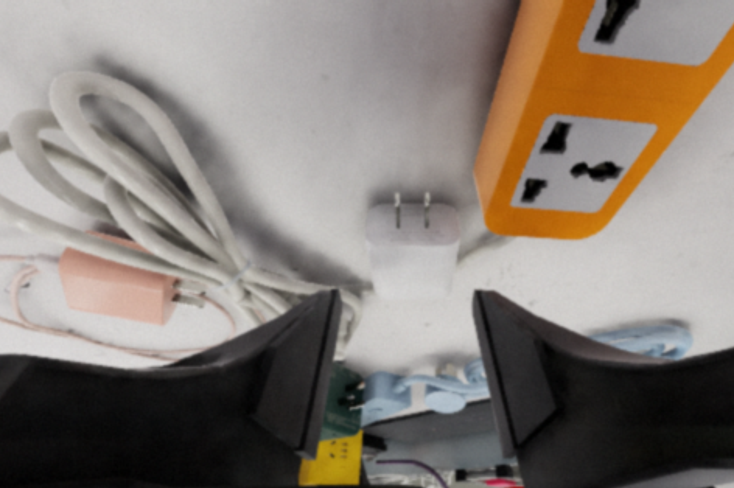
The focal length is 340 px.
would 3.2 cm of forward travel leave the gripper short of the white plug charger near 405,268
No.
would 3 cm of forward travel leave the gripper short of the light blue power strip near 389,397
No.
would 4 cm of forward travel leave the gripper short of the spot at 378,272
No.
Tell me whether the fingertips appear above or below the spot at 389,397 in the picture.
In the picture, the fingertips are above the spot at 389,397.
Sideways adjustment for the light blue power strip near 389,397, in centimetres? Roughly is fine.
From here, 2 cm to the left.
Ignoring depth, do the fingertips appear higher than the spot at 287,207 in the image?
No.
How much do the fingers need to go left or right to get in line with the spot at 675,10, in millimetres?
Something like 63 mm to the right.
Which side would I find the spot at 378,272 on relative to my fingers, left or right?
From what I can see, left.
